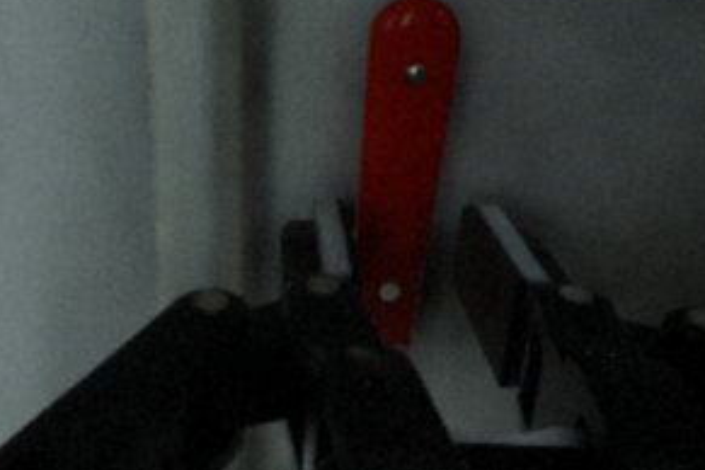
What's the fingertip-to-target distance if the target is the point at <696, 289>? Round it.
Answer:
around 8 cm
